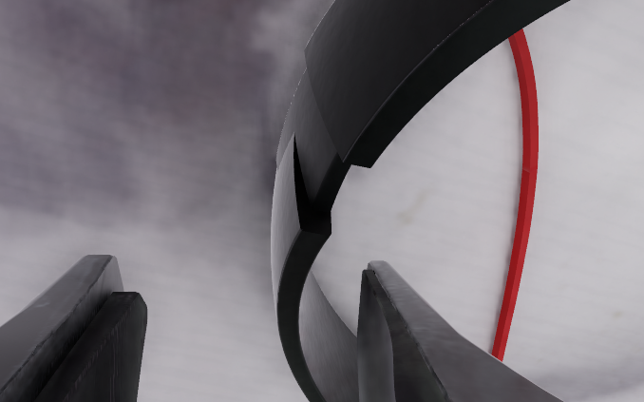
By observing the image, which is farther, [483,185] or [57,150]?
[483,185]

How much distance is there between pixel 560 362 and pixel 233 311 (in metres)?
0.084

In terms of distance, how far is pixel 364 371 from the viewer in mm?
137

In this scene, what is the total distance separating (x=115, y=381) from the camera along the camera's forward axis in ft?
0.415

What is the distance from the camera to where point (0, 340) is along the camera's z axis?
0.103 metres

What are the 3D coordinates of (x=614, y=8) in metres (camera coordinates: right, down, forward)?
(0.047, -0.031, 0.152)

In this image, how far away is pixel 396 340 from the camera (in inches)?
4.19

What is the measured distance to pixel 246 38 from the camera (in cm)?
13.8

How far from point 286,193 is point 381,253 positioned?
0.052m

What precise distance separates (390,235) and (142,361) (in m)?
0.055

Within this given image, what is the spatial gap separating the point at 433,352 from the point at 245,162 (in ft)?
0.205

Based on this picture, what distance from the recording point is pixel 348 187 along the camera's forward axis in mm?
165

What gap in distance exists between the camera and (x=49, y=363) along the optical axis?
106mm

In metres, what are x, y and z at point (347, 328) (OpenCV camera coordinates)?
(0.005, 0.025, 0.189)

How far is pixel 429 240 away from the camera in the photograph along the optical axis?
18.0 cm

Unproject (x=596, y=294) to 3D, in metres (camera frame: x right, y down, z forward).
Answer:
(0.058, 0.020, 0.205)

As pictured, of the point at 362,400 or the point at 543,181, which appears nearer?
the point at 362,400

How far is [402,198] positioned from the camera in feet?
0.558

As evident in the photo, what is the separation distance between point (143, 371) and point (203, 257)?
0.108 feet

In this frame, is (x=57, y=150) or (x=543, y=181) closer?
(x=57, y=150)

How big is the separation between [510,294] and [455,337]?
89 mm
